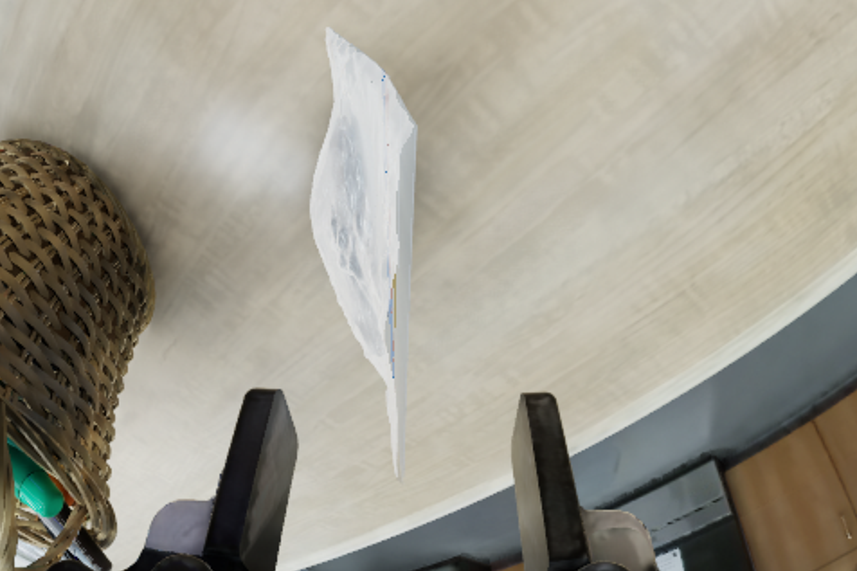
How far must the arm move sideways so the gripper is aligned with the wicker basket at pixel (17, 193)? A rough figure will do. -> Left 0.14 metres.
Please estimate how far the wicker basket at pixel (17, 193) lies ahead of the gripper tips along its pointing axis. A rough figure will do. -> Approximately 0.06 metres.
How far apart sideways are the gripper tips and the point at (90, 218), and in what direction? A rough figure will do. -> Left 0.13 metres.
Robot, is the point at (389, 18) under 0.3 metres from your finger tips? -> Yes.
